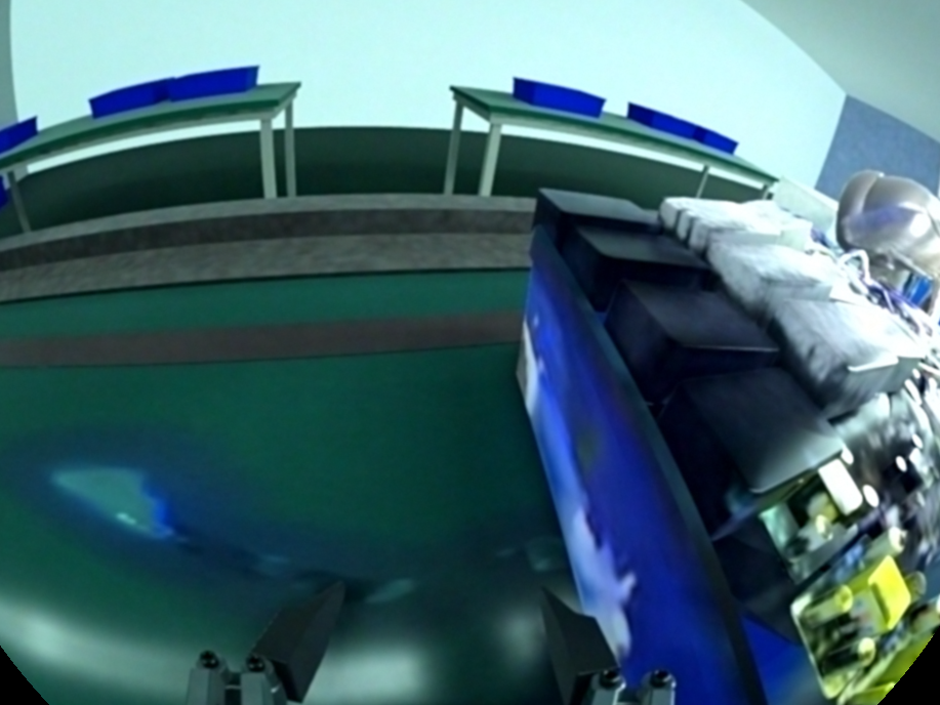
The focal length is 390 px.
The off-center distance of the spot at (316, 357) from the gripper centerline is 9.3 cm left.
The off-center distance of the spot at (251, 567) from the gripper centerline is 9.3 cm left.
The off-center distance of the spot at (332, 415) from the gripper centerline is 7.0 cm left.
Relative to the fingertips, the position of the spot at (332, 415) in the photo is higher.
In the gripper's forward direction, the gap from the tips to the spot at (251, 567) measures 1.2 cm.
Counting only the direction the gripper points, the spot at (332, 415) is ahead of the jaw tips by 8.8 cm.
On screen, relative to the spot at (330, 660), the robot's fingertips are higher.
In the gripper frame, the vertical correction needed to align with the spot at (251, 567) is 1.0 cm down.
